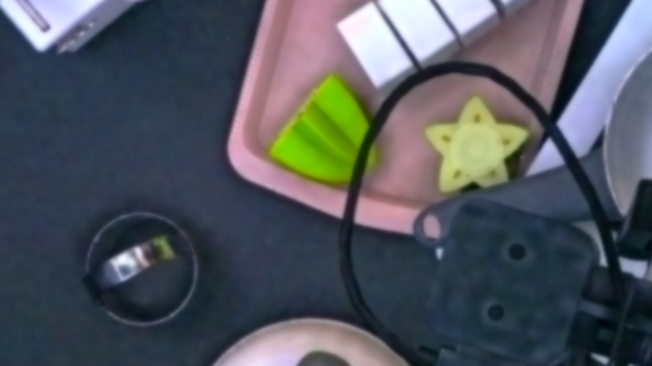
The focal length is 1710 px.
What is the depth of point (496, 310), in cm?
55.2
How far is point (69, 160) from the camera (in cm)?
88.6
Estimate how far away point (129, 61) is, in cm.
88.1
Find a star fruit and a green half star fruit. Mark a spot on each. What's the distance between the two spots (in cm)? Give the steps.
Star fruit: pixel (462, 164), depth ~ 81.2 cm
Green half star fruit: pixel (335, 148), depth ~ 81.6 cm
Offset across the image ~ 6.1 cm
Depth offset = 81.6 - 81.2 = 0.4 cm
Total distance = sqrt(offset across the image**2 + depth offset**2) = sqrt(6.1**2 + 0.4**2) = 6.1 cm
